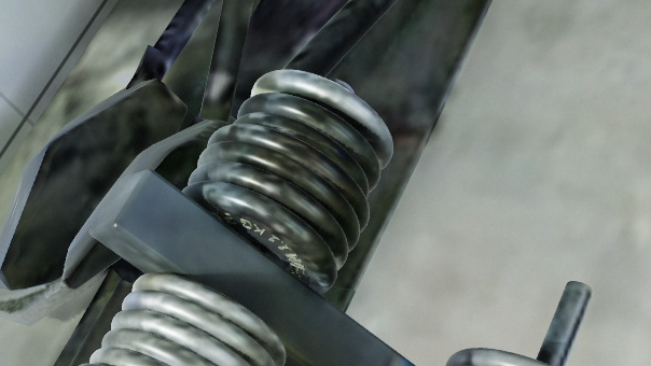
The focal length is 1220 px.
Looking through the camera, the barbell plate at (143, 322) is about eighty-three centimetres away.
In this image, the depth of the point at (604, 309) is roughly one hundred ninety-eight centimetres.
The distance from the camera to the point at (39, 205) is two hundred twelve centimetres.
